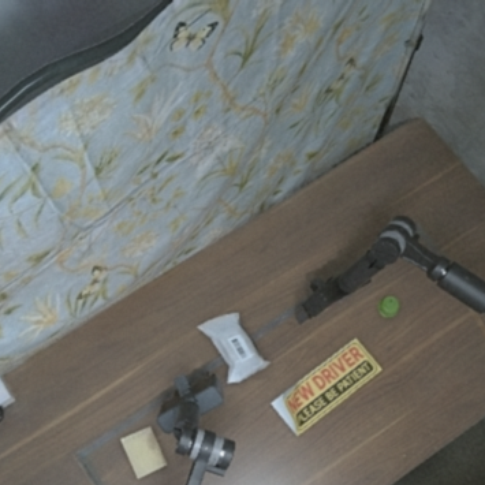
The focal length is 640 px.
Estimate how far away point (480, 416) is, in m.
1.527
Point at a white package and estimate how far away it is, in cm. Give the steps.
Position in the image: (231, 351)
Edges: (218, 317), (250, 375)
Apparent size = √((250 − 218)² + (375 − 317)²) = 66 px
Physical size ≈ 16.6 cm
Distance from the camera = focal length × physical size / apparent size = 640 × 16.6 / 66 = 161.0 cm
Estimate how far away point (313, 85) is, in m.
1.311
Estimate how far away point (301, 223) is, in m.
1.669
